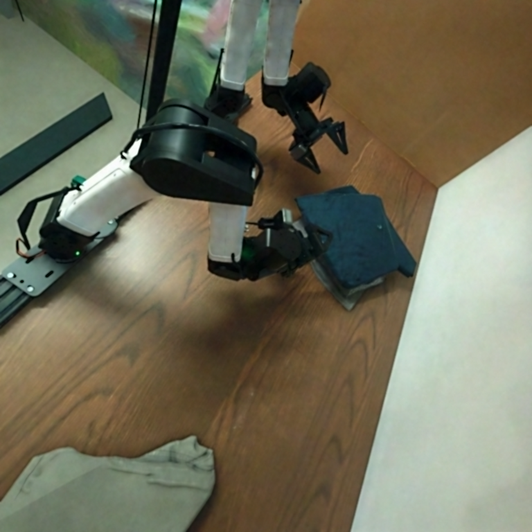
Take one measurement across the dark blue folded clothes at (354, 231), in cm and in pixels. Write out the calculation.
Physical size ≈ 27.8 cm
Edge pixels: (331, 189), (379, 277)
Apparent size = √((379 − 331)² + (277 − 189)²) = 100 px
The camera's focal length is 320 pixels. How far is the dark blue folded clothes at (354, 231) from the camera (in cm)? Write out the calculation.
Distance from the camera = focal length × physical size ÷ apparent size = 320 × 27.8 ÷ 100 = 89.0 cm
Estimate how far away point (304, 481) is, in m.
0.63
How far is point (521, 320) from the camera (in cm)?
60.6
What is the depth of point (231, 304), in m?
0.71
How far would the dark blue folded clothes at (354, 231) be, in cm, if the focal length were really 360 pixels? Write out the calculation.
Distance from the camera = focal length × physical size ÷ apparent size = 360 × 27.8 ÷ 100 = 100.1 cm
